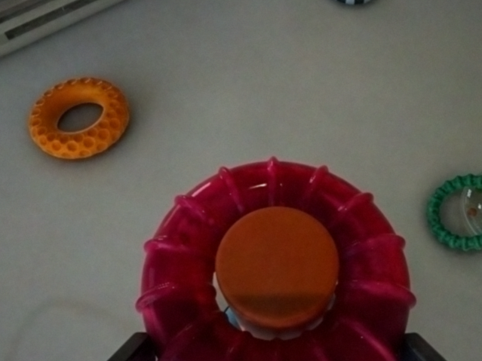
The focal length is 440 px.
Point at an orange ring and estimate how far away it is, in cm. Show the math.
Position in the image: (78, 144)
Edges: (31, 135), (126, 101)
Span in the image = √((126 - 31)² + (135 - 101)²) = 101 px
Physical span ≈ 8.8 cm
Distance = focal length × physical span / span in the image = 440 × 8.8 / 101 = 38.3 cm
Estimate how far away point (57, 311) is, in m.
0.327
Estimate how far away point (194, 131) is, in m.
0.411
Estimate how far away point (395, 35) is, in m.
0.474
